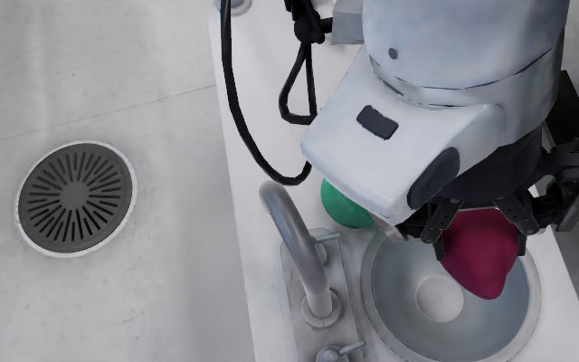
[INFO] camera depth of the point at (353, 71): 28cm
[INFO] estimated depth of the grey tap at (297, 229): 42cm
[INFO] sensor-to-tap handle at (326, 355) distance: 47cm
[INFO] measured depth of the point at (545, 270): 55cm
